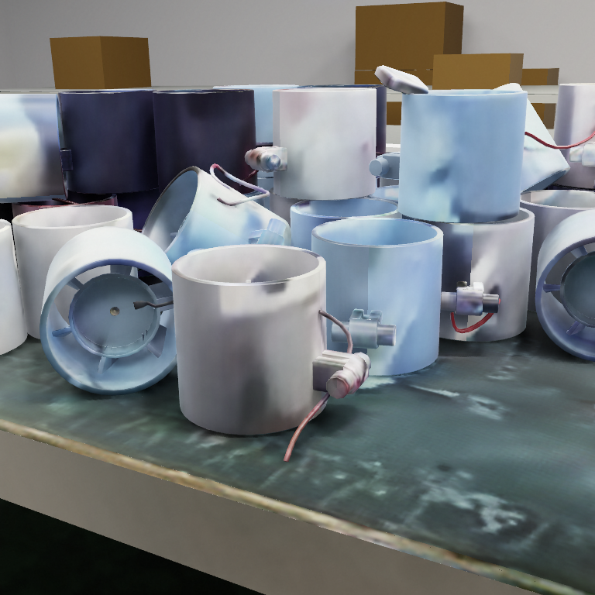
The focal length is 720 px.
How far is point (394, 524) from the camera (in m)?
0.202
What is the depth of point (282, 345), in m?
0.243
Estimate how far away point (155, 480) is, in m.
0.230
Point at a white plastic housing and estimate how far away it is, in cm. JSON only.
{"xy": [251, 377], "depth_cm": 24.4}
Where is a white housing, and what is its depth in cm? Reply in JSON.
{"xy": [318, 138], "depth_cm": 36.5}
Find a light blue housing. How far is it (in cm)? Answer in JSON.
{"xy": [456, 146], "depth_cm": 30.8}
